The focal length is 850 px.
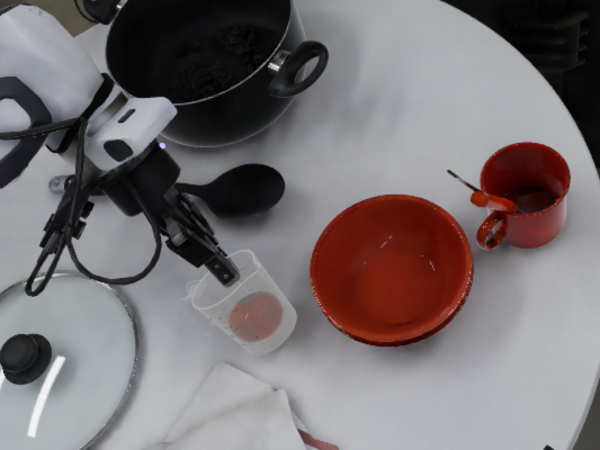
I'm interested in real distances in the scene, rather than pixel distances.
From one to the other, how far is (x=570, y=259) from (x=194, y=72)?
554 mm

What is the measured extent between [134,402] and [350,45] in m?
0.52

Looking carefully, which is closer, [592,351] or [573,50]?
[592,351]

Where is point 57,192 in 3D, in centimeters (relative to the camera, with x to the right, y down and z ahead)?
(-31.1, -4.1, 108.7)

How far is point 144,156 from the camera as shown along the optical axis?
0.82 metres

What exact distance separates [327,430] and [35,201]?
1.673ft

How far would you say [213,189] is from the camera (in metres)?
1.02

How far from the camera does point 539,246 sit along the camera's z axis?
0.89 metres

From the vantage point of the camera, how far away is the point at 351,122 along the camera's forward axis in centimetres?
103.7

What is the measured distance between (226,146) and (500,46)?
35.8 centimetres

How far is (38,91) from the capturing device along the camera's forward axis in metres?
0.78

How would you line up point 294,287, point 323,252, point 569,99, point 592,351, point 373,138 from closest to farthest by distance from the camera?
point 592,351 → point 323,252 → point 294,287 → point 373,138 → point 569,99

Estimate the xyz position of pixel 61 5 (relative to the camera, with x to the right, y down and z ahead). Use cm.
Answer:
(-69.0, -63.7, 244.6)

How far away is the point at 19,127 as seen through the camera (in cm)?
76.1

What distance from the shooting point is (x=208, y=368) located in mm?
923

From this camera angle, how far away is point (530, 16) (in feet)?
4.25

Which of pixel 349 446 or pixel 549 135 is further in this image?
pixel 549 135
